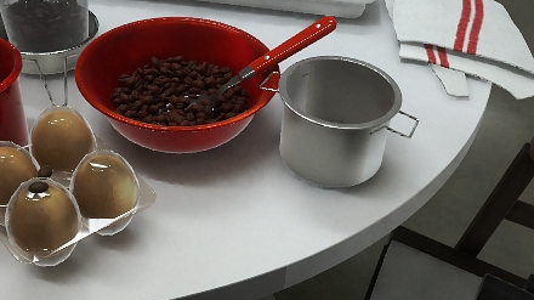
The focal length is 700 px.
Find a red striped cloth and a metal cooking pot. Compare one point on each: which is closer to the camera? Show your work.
Red striped cloth: pixel (455, 21), depth: about 78.1 cm
Metal cooking pot: pixel (340, 151), depth: about 54.3 cm
Compare the depths: 54.3 < 78.1
Closer to the camera: metal cooking pot
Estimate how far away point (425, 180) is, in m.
0.593
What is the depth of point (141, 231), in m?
0.510
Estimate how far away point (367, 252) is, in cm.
148.2
